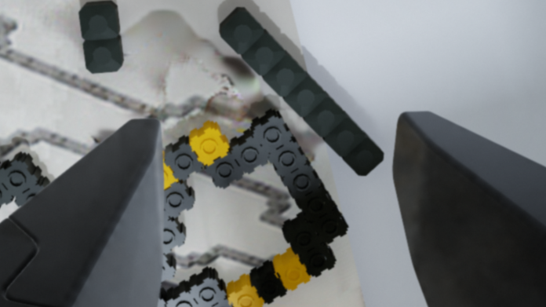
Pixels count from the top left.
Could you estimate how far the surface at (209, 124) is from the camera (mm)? It's 195 mm away.
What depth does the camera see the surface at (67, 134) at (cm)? 19.6 cm.
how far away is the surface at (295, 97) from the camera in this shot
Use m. That's 0.192 m.
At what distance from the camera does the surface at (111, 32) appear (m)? The depth is 0.182 m.
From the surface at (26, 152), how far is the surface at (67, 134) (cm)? Straight line: 1.2 cm.
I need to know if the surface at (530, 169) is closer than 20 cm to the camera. yes
